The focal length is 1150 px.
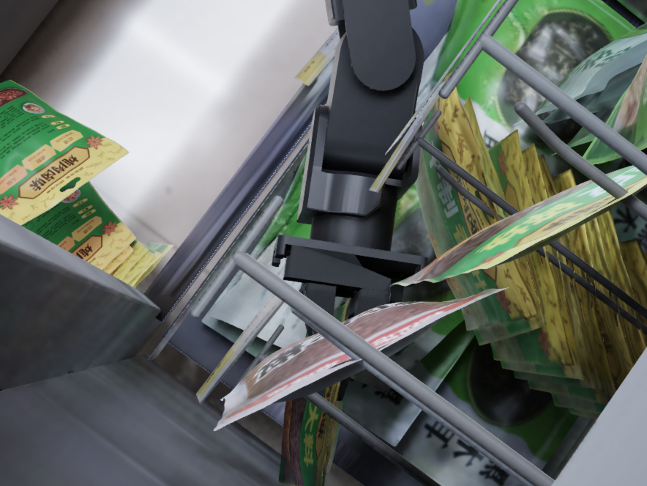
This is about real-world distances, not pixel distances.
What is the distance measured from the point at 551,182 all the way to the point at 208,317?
43.7 centimetres

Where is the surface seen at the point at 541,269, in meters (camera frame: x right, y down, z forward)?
(0.145, 0.018, 0.769)

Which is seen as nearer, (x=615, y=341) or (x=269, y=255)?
(x=615, y=341)

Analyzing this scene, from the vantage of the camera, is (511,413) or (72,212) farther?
(72,212)

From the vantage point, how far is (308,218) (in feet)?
2.63

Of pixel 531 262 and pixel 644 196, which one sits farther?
pixel 644 196

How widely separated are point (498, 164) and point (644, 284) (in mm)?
131

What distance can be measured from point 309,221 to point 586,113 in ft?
1.50

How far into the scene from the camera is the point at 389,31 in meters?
0.77

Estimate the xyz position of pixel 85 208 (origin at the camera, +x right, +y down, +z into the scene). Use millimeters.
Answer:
(-250, -36, 1215)

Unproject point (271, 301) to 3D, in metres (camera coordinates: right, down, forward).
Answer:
(-0.032, 0.036, 0.711)

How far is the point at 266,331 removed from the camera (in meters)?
1.03

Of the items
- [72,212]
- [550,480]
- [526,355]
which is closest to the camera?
[550,480]

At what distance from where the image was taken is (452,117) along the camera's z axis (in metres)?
0.77

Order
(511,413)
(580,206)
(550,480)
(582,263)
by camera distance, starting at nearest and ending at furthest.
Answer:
1. (550,480)
2. (580,206)
3. (582,263)
4. (511,413)

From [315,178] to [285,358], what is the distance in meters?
0.31

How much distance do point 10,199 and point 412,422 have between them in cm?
41.5

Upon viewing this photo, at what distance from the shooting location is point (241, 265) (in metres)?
0.35

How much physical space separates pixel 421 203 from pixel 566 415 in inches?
12.43

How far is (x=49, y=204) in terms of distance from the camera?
104.2 centimetres

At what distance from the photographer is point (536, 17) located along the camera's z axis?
41.06 inches

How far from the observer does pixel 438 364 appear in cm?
104.5

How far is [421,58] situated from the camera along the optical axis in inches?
30.61
